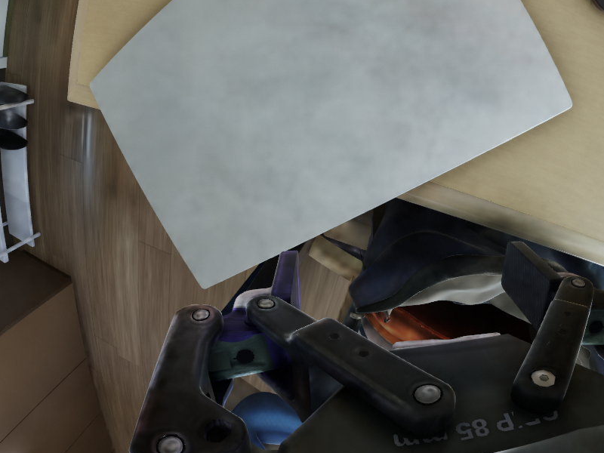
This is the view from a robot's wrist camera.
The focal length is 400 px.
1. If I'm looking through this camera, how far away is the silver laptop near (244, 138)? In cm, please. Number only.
29.8
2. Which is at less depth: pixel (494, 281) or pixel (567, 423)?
pixel (567, 423)
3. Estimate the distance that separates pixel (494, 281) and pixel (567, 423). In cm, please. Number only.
24.2
